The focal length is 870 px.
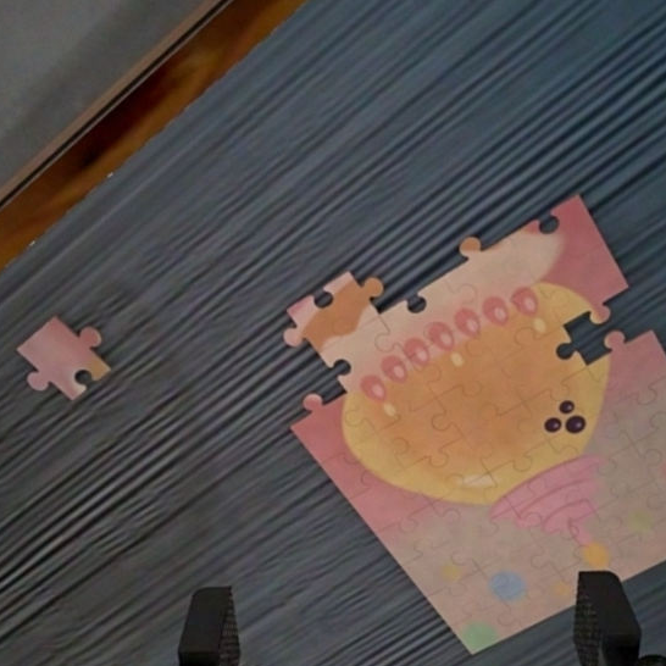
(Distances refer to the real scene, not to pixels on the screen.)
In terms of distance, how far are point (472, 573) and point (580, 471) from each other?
4.9 cm

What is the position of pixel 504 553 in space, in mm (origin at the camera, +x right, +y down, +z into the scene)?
(55, 70, 272)

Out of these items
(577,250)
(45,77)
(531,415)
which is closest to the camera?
(577,250)

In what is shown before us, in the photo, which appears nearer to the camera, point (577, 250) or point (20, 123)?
point (577, 250)

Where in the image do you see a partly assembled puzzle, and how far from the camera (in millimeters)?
(447, 437), 255 millimeters

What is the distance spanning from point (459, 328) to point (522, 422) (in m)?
0.036

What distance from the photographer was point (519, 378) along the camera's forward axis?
0.247m

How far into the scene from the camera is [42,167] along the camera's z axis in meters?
0.869

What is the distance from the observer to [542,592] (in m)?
0.278

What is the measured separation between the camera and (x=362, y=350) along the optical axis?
0.245 m

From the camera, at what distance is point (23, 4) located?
0.646 m

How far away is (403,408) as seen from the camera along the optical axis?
0.826 feet

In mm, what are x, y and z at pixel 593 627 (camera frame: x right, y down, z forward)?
(49, 56, 160)

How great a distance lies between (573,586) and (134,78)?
2.263 feet

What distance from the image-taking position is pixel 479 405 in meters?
0.251

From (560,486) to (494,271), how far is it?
0.242 ft

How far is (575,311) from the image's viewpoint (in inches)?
9.40

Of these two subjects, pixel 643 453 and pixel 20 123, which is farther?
pixel 20 123
